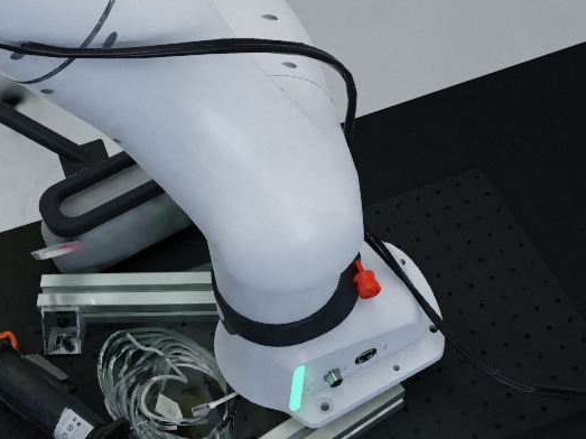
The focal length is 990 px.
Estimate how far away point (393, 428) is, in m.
0.973
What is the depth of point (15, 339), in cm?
105.6
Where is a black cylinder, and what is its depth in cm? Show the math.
Pixel: (54, 399)
Edges: (33, 423), (68, 375)
Apparent span = √((68 − 33)² + (423 − 375)²) = 59 px
Physical span ≈ 5.6 cm
Depth = focal length × physical span ÷ apparent span = 990 × 5.6 ÷ 59 = 94.0 cm
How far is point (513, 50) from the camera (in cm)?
221.2
